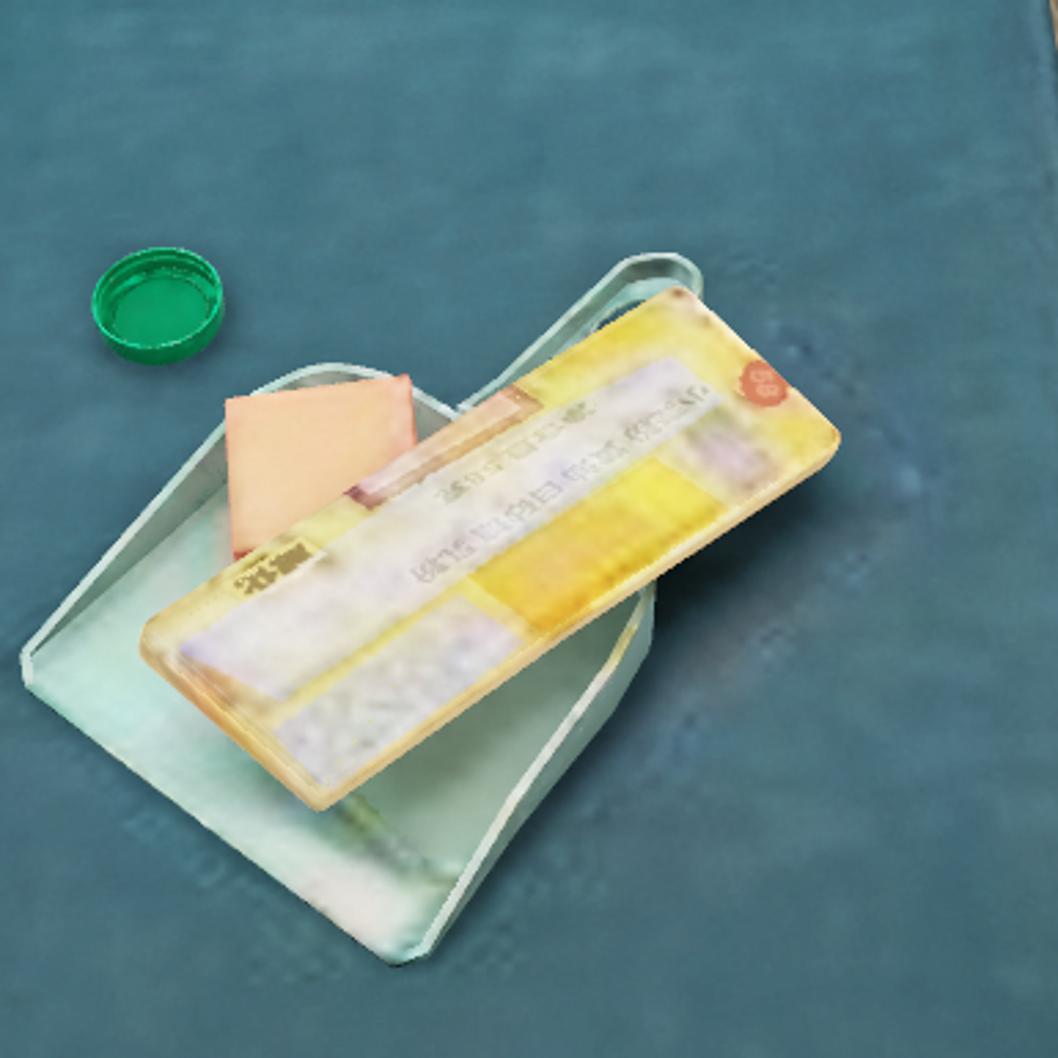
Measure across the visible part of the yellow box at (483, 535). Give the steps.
True span ~ 6.3 cm
Edges: (419, 442), (557, 643)
Span in the image = sqrt((557 - 419)**2 + (643 - 442)**2) = 244 px
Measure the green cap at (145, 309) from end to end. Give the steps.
True span ~ 3.8 cm
Edges: (96, 319), (222, 294)
Span in the image = sqrt((222 - 96)**2 + (319 - 294)**2) = 128 px
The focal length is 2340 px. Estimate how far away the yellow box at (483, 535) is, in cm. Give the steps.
Depth = focal length * true span / span in the image = 2340 * 6.3 / 244 = 60.4 cm
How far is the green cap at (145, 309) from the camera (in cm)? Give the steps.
Depth = focal length * true span / span in the image = 2340 * 3.8 / 128 = 69.5 cm
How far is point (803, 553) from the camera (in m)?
0.65
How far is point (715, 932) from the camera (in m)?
0.58
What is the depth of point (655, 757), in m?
0.61
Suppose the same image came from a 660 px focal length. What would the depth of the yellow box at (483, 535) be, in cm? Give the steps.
Depth = focal length * true span / span in the image = 660 * 6.3 / 244 = 17.0 cm
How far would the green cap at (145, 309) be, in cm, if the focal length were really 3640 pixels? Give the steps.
Depth = focal length * true span / span in the image = 3640 * 3.8 / 128 = 108.1 cm
